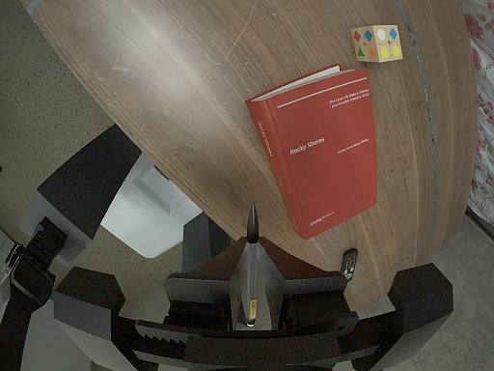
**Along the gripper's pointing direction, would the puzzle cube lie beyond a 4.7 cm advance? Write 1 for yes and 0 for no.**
1

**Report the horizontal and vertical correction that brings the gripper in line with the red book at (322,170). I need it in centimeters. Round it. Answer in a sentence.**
Correction is 10 cm to the right and 1 cm up.

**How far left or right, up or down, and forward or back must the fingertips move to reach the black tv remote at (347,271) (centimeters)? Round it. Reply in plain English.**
25 cm to the right, 28 cm down and 24 cm forward to reach the black tv remote.

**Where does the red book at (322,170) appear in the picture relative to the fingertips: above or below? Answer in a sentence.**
The red book at (322,170) appears above the fingertips in the picture.

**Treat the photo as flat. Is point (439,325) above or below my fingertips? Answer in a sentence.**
In the photo, point (439,325) is below the fingertips.

